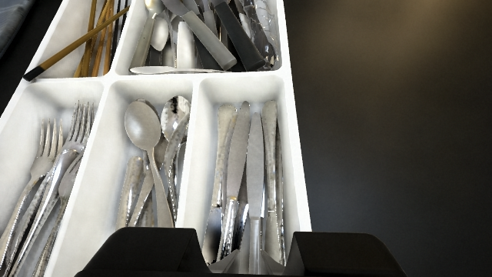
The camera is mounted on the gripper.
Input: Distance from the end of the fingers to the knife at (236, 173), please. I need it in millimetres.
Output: Around 75 mm, I'd say.
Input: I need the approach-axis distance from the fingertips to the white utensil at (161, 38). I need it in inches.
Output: It's 7.5 in.
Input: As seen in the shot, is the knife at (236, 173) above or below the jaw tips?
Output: In the shot, the knife at (236, 173) is above the jaw tips.
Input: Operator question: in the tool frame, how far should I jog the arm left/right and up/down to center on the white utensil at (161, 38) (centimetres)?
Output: The gripper should go 12.1 cm left and 15.3 cm up.
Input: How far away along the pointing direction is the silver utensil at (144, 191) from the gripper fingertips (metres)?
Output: 0.057 m forward.
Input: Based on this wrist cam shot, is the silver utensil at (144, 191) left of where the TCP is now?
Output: Yes
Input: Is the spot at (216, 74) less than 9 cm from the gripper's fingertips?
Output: No
